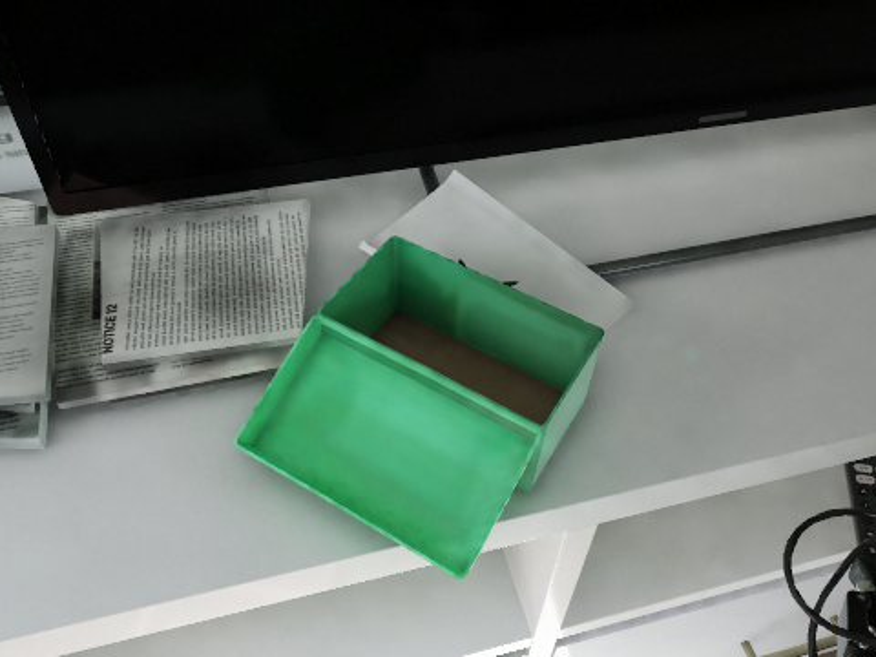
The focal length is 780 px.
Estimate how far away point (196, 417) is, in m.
0.453
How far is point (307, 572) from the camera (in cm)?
39.8
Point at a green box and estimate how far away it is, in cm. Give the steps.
Position in the image: (415, 407)
Edge pixels: (308, 322), (545, 463)
Size in the image = √((545 − 308)² + (463 − 322)²) = 276 px
Actual size ≈ 14.8 cm
Distance = focal length × actual size / size in the image = 780 × 14.8 / 276 = 41.8 cm
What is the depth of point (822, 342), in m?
0.508
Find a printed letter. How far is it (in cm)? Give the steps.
Position in the image: (229, 280)
Edge pixels: (102, 295), (306, 273)
Size in the image = √((306 − 102)² + (295 − 273)²) = 205 px
Actual size ≈ 12.4 cm
Distance = focal length × actual size / size in the image = 780 × 12.4 / 205 = 47.2 cm
